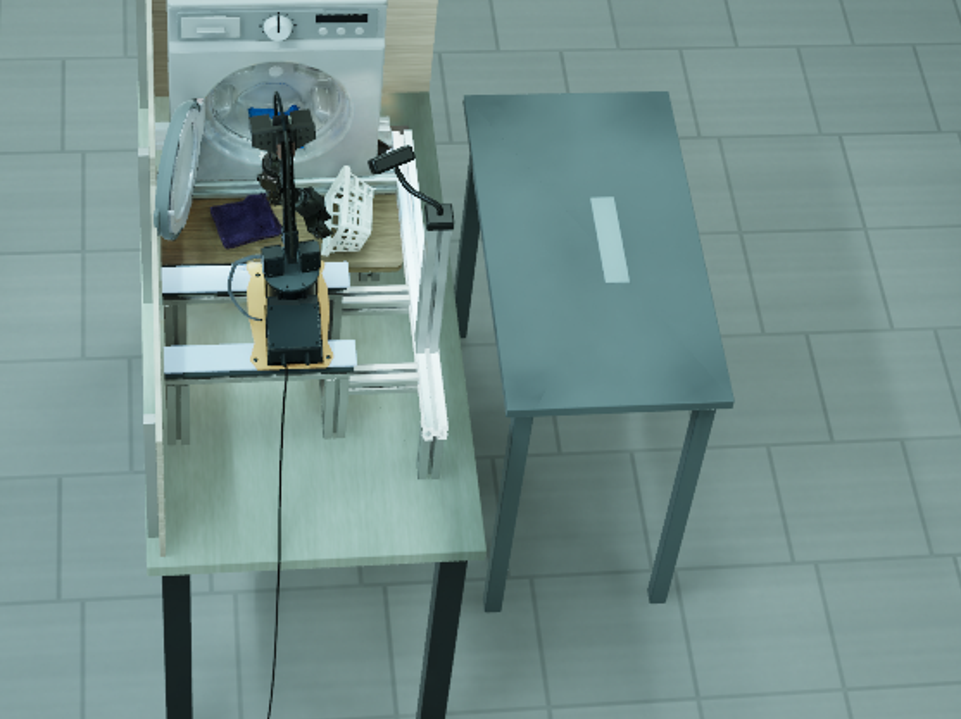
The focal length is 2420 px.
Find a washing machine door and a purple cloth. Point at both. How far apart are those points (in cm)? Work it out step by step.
Washing machine door: at (175, 156), depth ≈ 412.0 cm
Purple cloth: at (249, 226), depth ≈ 444.0 cm
Offset across the image ≈ 15.1 cm
Depth offset = 444.0 − 412.0 = 32.0 cm
Straight-line distance = √(offset across the image² + depth offset²) = √(15.1² + 32.0²) = 35.4 cm
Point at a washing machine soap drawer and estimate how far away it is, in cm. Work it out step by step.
Pixel: (228, 30)
Edge pixels: (181, 26), (239, 26)
Span in pixels = 239 − 181 = 58 px
True span ≈ 9.9 cm
Distance = focal length × true span ÷ span in pixels = 2420 × 9.9 ÷ 58 = 413.1 cm
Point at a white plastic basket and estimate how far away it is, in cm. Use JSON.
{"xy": [342, 181], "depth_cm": 447.1}
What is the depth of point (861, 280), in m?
5.666
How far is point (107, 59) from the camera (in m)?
5.880
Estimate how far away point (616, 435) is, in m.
5.298
